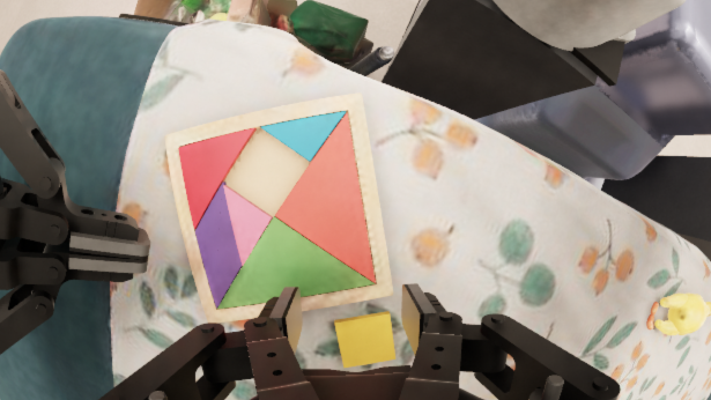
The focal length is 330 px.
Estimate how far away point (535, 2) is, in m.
0.159
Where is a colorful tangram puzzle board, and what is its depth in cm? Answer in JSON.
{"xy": [260, 165], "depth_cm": 18.0}
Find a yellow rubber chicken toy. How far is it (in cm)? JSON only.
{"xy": [689, 320], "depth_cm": 21.6}
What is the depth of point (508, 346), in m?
0.094
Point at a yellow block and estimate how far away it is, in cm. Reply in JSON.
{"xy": [361, 341], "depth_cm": 20.2}
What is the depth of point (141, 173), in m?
0.173
